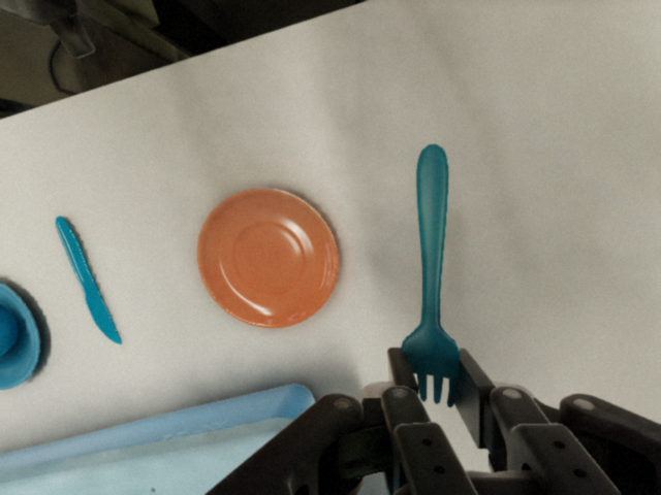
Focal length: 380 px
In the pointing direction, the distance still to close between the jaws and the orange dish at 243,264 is 10 cm.
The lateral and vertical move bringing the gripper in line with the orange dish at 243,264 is 11 cm left and 3 cm up.
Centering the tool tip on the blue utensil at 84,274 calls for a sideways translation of 23 cm left.
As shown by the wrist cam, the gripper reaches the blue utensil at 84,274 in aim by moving up.
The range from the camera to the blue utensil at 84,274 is 29 cm.
